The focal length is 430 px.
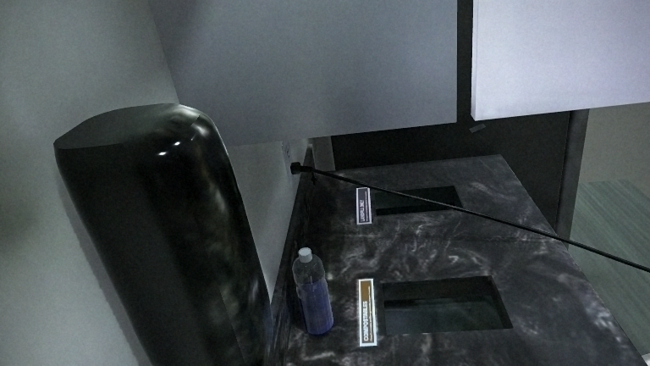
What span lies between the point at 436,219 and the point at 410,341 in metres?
0.402

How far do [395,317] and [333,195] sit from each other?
42.4 cm

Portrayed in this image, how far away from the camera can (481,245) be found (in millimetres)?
1010

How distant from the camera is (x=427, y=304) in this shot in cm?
101.6

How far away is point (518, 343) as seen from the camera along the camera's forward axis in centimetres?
76.3

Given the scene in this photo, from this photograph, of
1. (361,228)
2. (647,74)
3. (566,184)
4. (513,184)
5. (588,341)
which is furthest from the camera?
(566,184)

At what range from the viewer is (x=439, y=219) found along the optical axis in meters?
1.122

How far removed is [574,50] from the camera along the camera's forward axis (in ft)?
1.446

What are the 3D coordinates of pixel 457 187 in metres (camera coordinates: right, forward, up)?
(0.381, 1.248, -0.013)

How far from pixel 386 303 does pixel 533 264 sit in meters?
0.333

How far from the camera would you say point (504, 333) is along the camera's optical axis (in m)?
0.786

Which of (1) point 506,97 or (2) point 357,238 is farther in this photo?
(2) point 357,238

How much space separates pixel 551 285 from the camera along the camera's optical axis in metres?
0.870

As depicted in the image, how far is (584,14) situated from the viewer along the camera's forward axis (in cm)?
42.4

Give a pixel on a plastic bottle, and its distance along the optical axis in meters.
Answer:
(304, 273), 0.768 meters

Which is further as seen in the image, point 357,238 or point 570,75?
point 357,238

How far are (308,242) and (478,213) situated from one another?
421 mm

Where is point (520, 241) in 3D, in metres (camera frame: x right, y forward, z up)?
(0.452, 1.004, -0.134)
